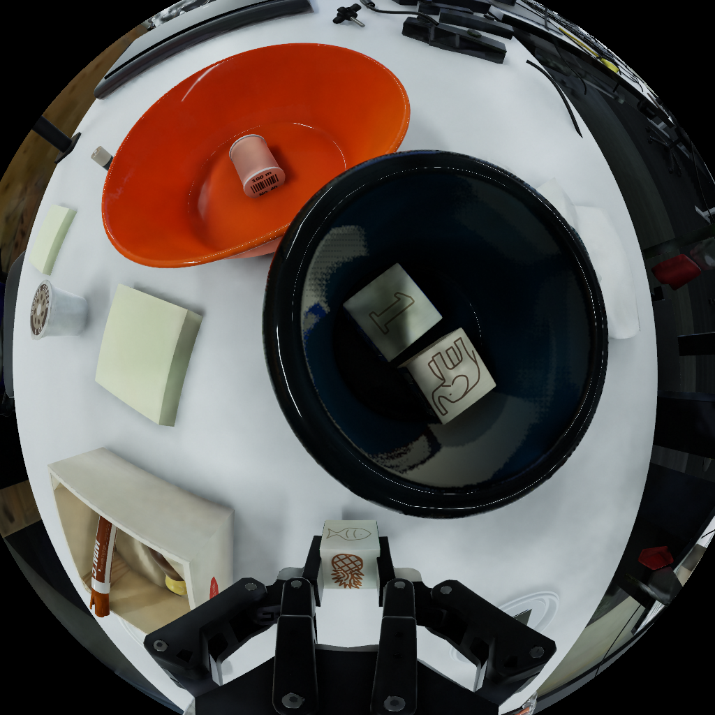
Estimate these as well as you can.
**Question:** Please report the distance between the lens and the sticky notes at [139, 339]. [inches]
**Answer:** The sticky notes at [139, 339] sits about 5.5 inches away.

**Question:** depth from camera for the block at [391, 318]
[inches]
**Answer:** It's 4.2 inches away.

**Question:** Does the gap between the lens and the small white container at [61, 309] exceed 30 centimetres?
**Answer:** No.

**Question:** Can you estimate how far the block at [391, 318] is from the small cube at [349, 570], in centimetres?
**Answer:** Around 12.2 centimetres, point to point.

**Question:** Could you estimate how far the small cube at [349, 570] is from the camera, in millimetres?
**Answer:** The depth is 107 millimetres.

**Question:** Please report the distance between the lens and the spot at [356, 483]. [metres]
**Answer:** The spot at [356, 483] sits about 0.058 metres away.

